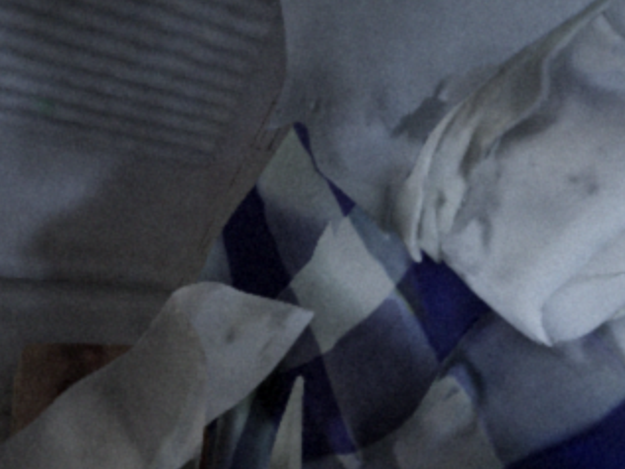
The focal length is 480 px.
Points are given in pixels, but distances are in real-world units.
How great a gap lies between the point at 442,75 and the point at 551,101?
0.032 metres

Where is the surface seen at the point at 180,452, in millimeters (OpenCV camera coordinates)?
(-28, 43, 100)

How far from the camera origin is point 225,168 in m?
0.324

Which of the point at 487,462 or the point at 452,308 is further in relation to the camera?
the point at 452,308

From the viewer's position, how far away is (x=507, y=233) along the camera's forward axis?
0.520ft

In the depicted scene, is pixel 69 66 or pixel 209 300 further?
pixel 69 66

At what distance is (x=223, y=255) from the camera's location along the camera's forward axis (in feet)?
1.001

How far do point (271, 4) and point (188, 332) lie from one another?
206 mm

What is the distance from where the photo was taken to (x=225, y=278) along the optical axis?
0.294 meters

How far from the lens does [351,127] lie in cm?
18.7

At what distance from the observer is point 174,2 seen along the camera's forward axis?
23.5 cm

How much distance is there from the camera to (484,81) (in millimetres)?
166

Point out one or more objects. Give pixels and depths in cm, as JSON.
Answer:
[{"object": "blue striped towel", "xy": [206, 326], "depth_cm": 17.1}]

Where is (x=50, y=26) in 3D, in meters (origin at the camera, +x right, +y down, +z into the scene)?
(-0.134, -0.106, 0.215)

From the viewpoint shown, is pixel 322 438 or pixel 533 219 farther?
pixel 322 438

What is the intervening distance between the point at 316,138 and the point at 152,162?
146mm

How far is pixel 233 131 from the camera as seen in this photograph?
308 millimetres

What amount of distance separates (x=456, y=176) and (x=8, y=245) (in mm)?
282
